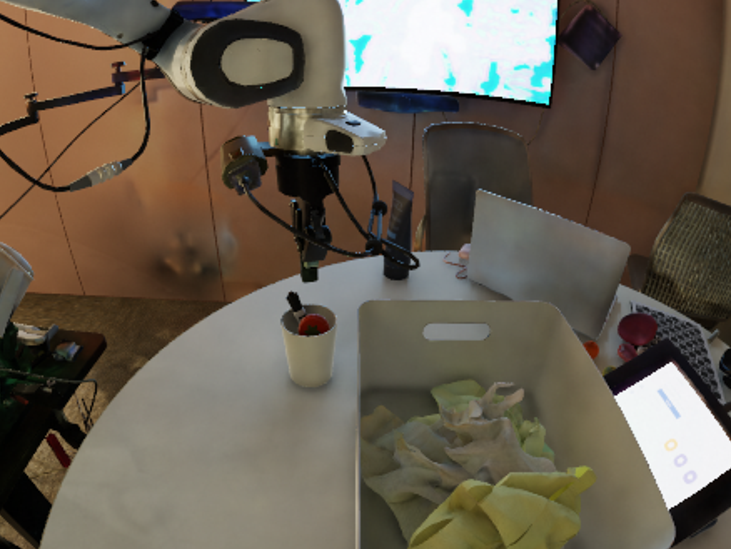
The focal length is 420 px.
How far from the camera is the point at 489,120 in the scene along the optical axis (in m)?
1.628

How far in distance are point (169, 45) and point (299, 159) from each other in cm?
20.4

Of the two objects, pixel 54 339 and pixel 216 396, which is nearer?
pixel 216 396

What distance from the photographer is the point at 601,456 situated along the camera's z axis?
40.0cm

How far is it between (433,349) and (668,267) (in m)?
1.320

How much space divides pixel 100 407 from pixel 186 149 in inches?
46.01

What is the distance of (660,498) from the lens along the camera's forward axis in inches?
11.28

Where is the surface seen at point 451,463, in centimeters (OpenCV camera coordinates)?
(9.7, 20.1, 41.3)

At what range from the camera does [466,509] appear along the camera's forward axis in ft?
1.111

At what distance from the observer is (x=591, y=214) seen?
5.997 ft

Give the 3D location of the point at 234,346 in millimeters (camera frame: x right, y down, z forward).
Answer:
(-227, 125, 691)

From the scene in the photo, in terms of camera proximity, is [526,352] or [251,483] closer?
[251,483]

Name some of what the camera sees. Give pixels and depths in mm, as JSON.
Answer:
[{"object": "laptop", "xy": [544, 269], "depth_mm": 772}, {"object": "yellow cloth", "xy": [496, 514], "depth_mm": 303}]

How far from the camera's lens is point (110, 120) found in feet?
5.148

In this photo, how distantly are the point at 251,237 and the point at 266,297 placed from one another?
3.722 feet

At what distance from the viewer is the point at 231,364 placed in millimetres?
650

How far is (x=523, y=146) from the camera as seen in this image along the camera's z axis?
4.401 ft

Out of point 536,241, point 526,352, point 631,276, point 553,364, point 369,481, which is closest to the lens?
point 369,481
